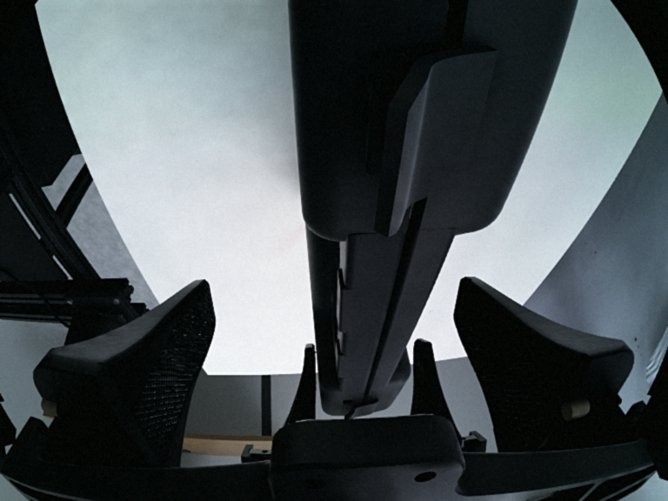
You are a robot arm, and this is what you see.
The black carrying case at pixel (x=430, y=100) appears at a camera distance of 1.8 in.
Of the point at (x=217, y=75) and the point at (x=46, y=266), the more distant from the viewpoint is the point at (x=46, y=266).
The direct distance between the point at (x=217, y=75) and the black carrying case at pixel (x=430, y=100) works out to 10.2 in.
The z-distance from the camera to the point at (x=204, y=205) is 13.9 in.
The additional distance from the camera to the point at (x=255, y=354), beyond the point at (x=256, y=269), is 8.2 in.
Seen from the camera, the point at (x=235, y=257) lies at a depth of 16.7 in.
